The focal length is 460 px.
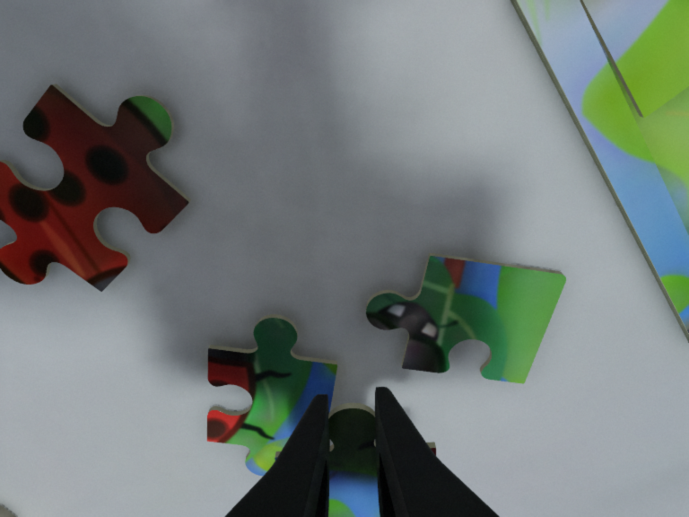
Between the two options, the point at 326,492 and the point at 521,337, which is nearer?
the point at 326,492

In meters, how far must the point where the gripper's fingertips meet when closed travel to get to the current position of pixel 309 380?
0.039

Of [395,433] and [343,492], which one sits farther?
[343,492]

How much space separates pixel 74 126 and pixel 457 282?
0.110 m

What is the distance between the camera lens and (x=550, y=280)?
0.135 metres

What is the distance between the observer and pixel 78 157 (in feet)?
0.388

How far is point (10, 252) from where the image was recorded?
0.130m

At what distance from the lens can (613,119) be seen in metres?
0.112

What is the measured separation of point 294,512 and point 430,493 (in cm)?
2.0

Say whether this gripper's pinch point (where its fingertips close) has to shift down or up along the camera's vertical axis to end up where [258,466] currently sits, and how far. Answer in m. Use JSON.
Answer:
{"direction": "down", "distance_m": 0.039}

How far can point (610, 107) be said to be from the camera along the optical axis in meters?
0.111

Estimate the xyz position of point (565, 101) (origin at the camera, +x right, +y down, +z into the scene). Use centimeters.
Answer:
(5.4, -3.8, 11.2)

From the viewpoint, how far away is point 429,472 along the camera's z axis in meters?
0.073

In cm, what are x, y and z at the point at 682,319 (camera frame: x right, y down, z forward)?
(10.2, 1.8, 13.9)

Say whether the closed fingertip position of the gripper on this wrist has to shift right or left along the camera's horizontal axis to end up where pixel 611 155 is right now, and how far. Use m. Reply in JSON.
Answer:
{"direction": "right", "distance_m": 0.066}

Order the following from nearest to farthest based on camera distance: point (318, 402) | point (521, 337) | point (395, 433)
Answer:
point (395, 433)
point (318, 402)
point (521, 337)

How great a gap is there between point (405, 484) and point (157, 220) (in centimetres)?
9.4

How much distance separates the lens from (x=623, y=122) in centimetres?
11.3

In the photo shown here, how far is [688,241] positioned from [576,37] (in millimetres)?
66

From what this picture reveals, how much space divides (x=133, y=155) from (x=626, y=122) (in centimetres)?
12.4

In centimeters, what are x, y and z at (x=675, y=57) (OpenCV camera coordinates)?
(7.6, -4.6, 10.6)

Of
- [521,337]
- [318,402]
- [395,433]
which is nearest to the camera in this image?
[395,433]

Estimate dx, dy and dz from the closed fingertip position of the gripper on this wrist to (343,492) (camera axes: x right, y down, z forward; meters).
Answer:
(-0.002, 0.026, 0.010)

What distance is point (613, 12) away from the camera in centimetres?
10.2

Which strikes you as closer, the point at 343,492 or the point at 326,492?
the point at 326,492

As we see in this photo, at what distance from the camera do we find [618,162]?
117mm

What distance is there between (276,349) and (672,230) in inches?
4.67
